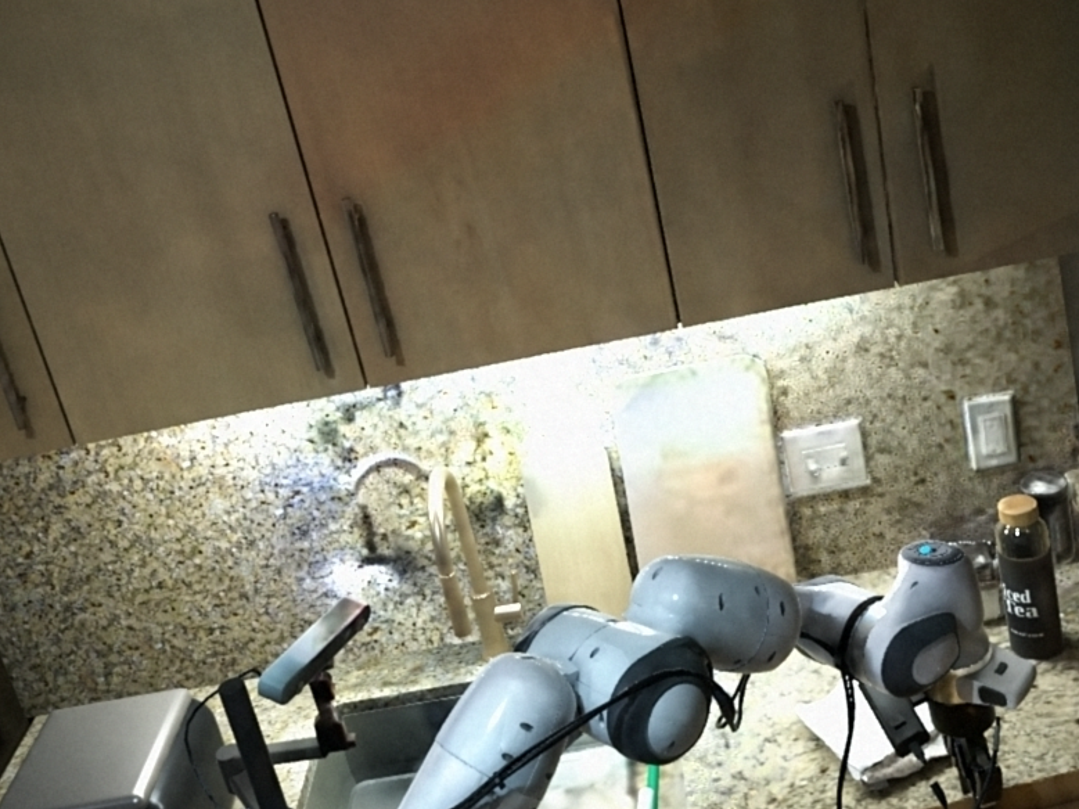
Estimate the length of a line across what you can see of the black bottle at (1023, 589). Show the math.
Physical span ≈ 7.0 cm
Endpoints: (1003, 593), (1056, 585)
Apparent span = √((1056 - 1003)² + (593 - 585)²) = 54 px
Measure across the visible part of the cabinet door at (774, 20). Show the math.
Physical span ≈ 27.1 cm
Endpoints: (630, 48), (862, 4)
Apparent span = √((862 - 630)² + (48 - 4)²) = 236 px
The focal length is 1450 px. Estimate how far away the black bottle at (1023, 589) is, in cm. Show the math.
Distance = focal length × physical span / apparent span = 1450 × 7.0 / 54 = 188.0 cm
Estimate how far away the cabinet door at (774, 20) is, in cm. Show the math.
Distance = focal length × physical span / apparent span = 1450 × 27.1 / 236 = 166.5 cm
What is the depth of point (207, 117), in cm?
174.7
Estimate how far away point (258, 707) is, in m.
2.307
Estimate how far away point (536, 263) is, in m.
1.796
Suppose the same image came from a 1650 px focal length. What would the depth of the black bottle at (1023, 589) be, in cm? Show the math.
Distance = focal length × physical span / apparent span = 1650 × 7.0 / 54 = 213.9 cm
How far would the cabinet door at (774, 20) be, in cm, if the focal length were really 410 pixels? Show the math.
Distance = focal length × physical span / apparent span = 410 × 27.1 / 236 = 47.1 cm
